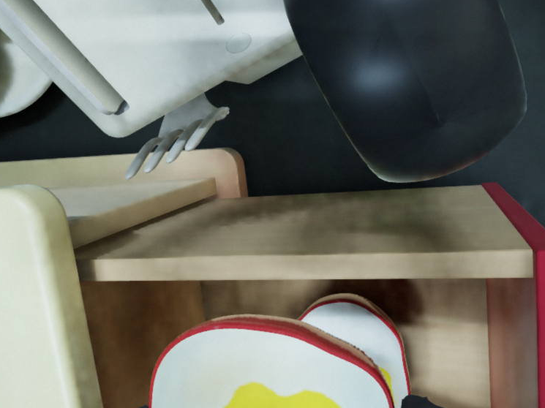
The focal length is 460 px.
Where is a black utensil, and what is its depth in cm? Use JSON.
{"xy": [361, 32], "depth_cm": 2.5}
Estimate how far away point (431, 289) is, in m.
0.175
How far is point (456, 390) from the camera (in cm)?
18.1
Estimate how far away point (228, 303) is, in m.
0.196
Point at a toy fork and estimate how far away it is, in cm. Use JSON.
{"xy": [198, 110], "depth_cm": 11.3}
